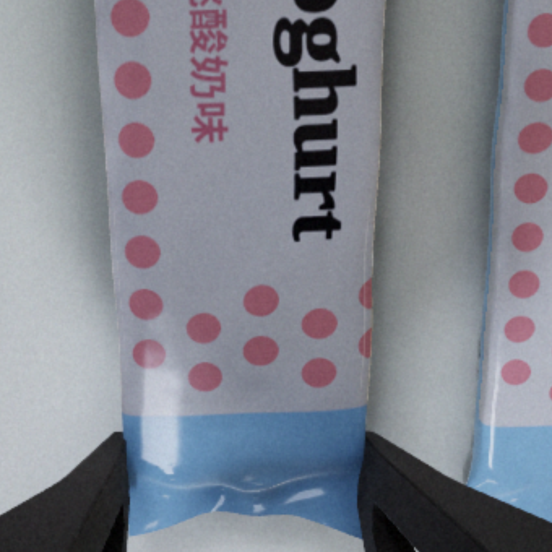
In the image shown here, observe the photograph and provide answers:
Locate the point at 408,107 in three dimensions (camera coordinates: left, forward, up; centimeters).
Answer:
(-2.5, 15.8, 3.2)

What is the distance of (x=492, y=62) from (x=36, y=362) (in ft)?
0.357

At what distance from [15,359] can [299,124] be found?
8.2cm

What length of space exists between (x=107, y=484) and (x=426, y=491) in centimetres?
4.8

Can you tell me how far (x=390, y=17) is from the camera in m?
0.151

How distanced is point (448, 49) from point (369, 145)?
33mm

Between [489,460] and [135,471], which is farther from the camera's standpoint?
[489,460]

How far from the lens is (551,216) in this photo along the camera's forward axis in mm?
161

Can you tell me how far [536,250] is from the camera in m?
0.164

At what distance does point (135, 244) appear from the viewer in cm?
13.7

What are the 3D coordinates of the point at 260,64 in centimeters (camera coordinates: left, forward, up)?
(0.2, 12.6, 3.3)

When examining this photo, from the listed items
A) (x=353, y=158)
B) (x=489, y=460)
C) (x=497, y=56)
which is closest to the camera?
(x=353, y=158)

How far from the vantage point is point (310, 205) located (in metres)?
0.137

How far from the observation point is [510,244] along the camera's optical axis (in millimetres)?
163

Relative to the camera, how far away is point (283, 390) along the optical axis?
152mm

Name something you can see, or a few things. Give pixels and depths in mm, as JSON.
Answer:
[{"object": "light blue bar", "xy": [258, 26], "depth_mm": 124}]

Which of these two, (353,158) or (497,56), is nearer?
(353,158)

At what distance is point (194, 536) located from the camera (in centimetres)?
19.5
